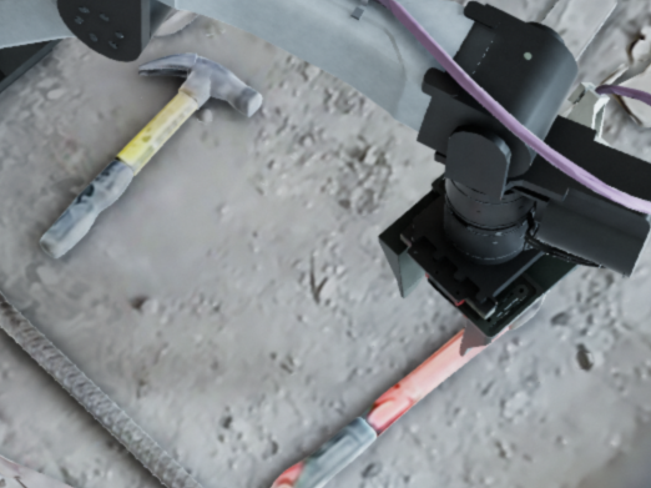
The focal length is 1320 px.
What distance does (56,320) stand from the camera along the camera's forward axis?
1.044 meters

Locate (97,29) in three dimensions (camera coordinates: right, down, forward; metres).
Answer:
(-0.143, -0.135, 0.821)

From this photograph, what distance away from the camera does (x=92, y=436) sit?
100.3 centimetres

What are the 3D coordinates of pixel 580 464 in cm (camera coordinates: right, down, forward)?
(18.8, 16.4, 101.4)

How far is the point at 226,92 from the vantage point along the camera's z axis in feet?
3.695

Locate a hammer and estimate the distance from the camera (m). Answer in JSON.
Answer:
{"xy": [354, 432], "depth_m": 0.999}

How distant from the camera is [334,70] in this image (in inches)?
30.31

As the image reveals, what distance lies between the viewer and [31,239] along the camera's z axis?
1075 mm

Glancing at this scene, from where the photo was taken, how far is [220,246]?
108.3cm

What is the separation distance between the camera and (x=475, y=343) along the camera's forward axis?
0.917 metres

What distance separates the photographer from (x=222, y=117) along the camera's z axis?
1139 millimetres
